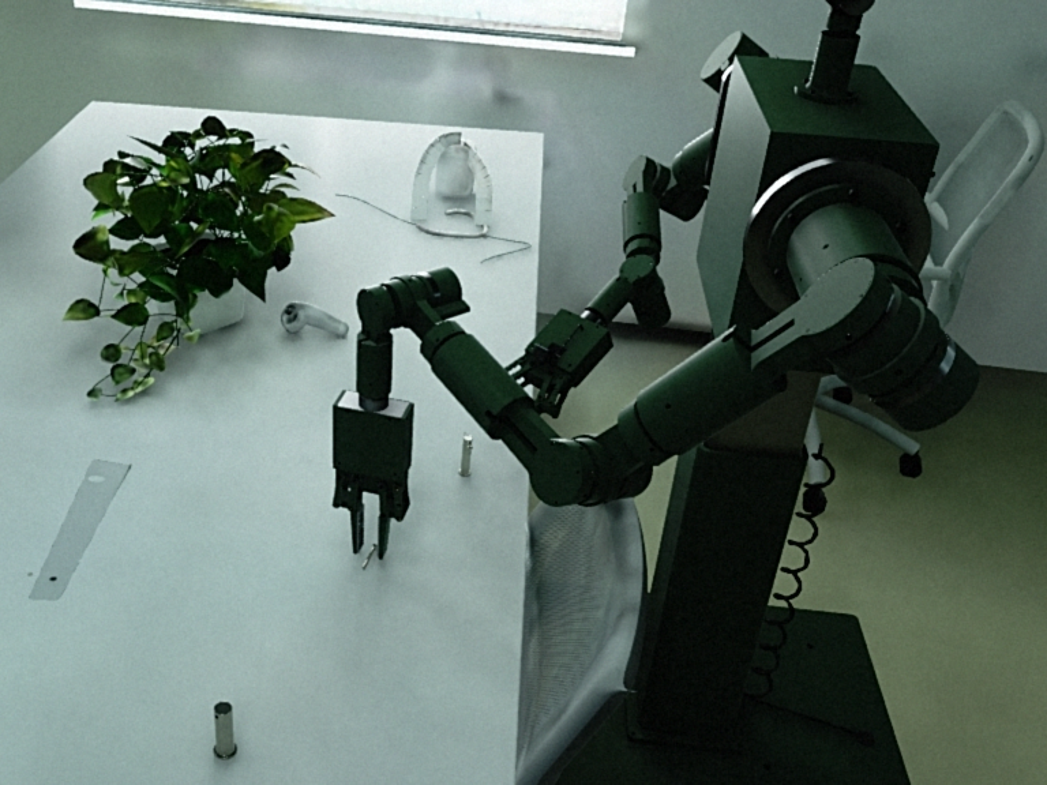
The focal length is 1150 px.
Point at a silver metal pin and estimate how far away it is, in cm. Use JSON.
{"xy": [222, 709], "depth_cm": 120.5}
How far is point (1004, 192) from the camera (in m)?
2.452
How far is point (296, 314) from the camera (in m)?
1.989
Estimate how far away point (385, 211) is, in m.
2.492
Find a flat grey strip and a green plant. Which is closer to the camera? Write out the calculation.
Flat grey strip: pixel (56, 578), depth ≈ 145.7 cm
Green plant: pixel (187, 292), depth ≈ 183.0 cm
Comparison: 145.7 < 183.0
Answer: flat grey strip
